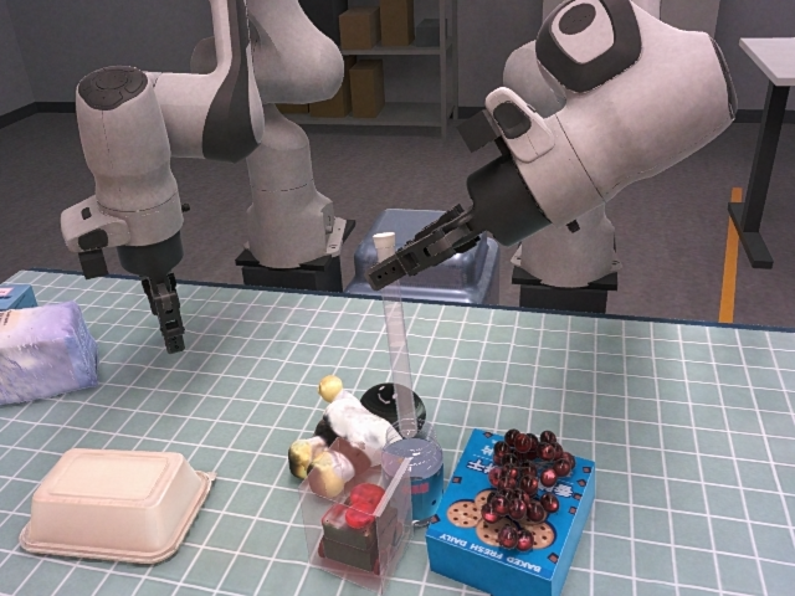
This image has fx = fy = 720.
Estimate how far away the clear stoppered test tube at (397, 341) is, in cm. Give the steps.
Real size ~ 15.9 cm
Edge pixels: (390, 283), (409, 438)
Size in pixels = sqrt((409 - 390)**2 + (438 - 283)**2) = 156 px
Distance from the camera = focal length * real size / size in pixels = 720 * 15.9 / 156 = 73.4 cm
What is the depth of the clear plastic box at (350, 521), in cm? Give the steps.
Real size ~ 13.0 cm
Edge pixels: (329, 572), (381, 450)
Size in pixels = sqrt((381 - 329)**2 + (572 - 450)**2) = 133 px
Distance from the camera = focal length * real size / size in pixels = 720 * 13.0 / 133 = 70.4 cm
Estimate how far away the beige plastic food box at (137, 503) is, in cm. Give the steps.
Real size ~ 16.3 cm
Edge pixels: (33, 493), (194, 509)
Size in pixels = sqrt((194 - 33)**2 + (509 - 493)**2) = 162 px
Distance from the camera = focal length * real size / size in pixels = 720 * 16.3 / 162 = 72.4 cm
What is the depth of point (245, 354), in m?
1.062
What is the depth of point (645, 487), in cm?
79.4
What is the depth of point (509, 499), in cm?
68.3
